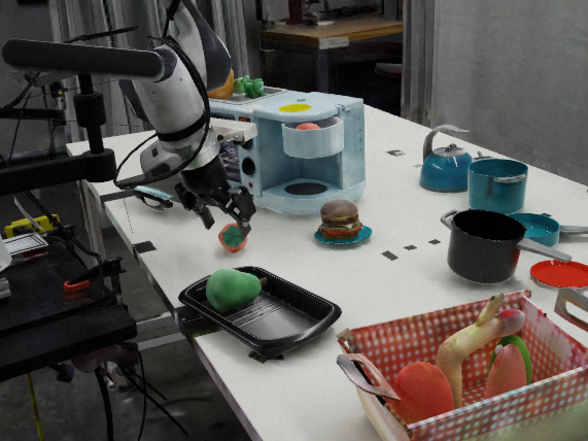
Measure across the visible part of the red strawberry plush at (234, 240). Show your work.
Physical size ≈ 4.8 cm
Edge pixels: (224, 227), (241, 249)
Size in the image = √((241 - 224)² + (249 - 227)²) = 28 px
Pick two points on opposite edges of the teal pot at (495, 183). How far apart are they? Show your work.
Physical size ≈ 10.9 cm
Edge pixels: (467, 181), (526, 188)
Size in the image = √((526 - 467)² + (188 - 181)²) = 59 px
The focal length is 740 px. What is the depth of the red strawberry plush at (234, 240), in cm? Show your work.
Distance from the camera = focal length · physical size / size in the image = 740 · 4.8 / 28 = 126.9 cm
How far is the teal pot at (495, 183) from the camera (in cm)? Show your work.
Distance from the camera = focal length · physical size / size in the image = 740 · 10.9 / 59 = 136.7 cm
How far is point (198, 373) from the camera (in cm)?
237.0
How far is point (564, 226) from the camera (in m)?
1.299
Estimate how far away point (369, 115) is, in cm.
219.7
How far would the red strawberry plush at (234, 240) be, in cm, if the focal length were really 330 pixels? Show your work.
Distance from the camera = focal length · physical size / size in the image = 330 · 4.8 / 28 = 56.6 cm
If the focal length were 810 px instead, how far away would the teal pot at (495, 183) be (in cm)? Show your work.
Distance from the camera = focal length · physical size / size in the image = 810 · 10.9 / 59 = 149.6 cm
